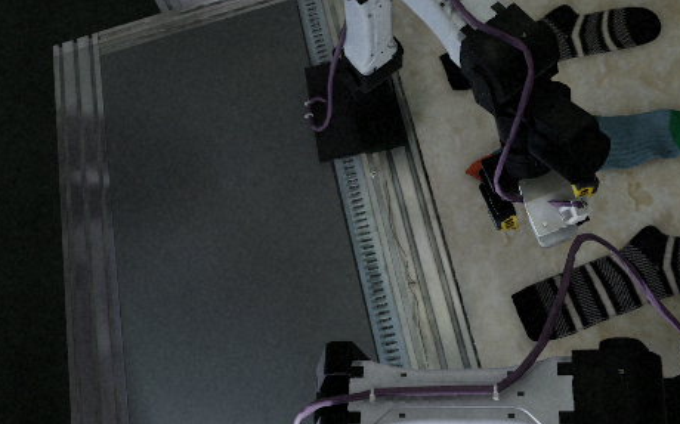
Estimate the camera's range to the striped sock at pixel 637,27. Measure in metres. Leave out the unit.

1.32

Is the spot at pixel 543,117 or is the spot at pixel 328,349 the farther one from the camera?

spot at pixel 543,117

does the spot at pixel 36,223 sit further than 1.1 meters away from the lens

Yep

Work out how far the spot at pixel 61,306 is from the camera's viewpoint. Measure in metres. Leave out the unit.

2.18

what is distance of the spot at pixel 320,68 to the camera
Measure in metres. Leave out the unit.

1.38

